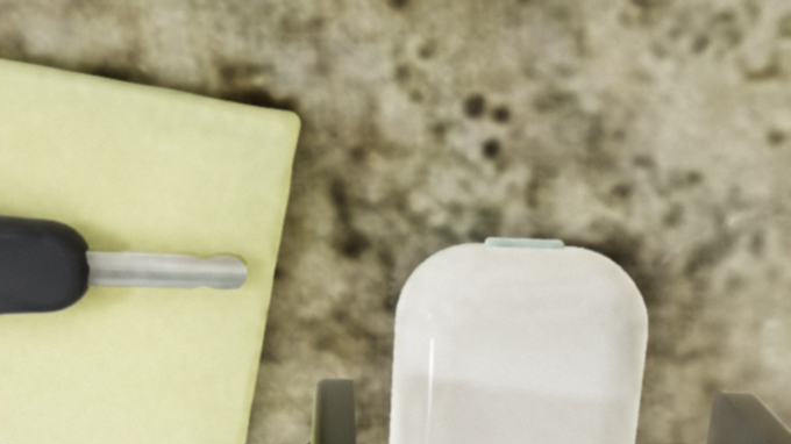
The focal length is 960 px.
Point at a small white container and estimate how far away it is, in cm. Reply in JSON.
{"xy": [526, 337], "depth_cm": 16.3}
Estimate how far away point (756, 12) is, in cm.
17.0
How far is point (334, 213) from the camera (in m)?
0.18
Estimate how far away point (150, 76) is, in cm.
17.4
